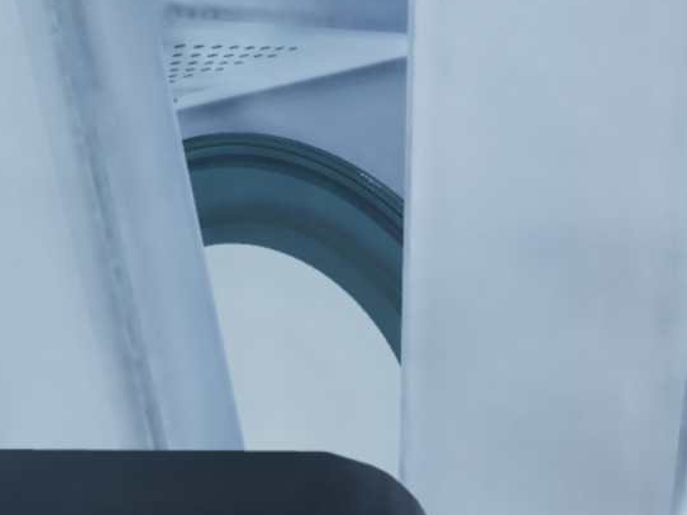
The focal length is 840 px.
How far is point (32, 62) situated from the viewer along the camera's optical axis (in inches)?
4.85

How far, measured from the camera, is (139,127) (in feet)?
0.465

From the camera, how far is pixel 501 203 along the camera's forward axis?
0.099 m

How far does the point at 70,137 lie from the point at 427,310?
0.059 meters

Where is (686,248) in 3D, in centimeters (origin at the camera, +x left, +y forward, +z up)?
(-3.6, 9.0, 0.1)

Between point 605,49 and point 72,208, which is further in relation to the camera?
point 72,208

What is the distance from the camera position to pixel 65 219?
12.7cm

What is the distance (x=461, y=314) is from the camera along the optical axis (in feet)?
0.341

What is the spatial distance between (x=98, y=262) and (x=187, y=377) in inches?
1.21

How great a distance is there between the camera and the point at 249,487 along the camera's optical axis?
0.023 metres

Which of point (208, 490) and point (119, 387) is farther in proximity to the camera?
point (119, 387)

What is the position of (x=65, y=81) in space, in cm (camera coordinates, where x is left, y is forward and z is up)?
(4.0, 12.1, 2.6)

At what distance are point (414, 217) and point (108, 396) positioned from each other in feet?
0.195

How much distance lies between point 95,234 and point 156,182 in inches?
0.87

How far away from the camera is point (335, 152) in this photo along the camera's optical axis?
1.113 feet

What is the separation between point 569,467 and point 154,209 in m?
0.080

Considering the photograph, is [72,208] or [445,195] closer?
[445,195]

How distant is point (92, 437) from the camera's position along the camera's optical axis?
0.134 metres

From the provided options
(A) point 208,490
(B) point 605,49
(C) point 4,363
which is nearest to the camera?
(A) point 208,490

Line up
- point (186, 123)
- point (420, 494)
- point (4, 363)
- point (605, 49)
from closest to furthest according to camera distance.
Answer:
point (605, 49) < point (420, 494) < point (4, 363) < point (186, 123)

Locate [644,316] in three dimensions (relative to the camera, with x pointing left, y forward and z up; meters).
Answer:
(-0.033, 0.093, -0.007)

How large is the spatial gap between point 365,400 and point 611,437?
0.242 m

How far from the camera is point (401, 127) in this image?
1.062ft
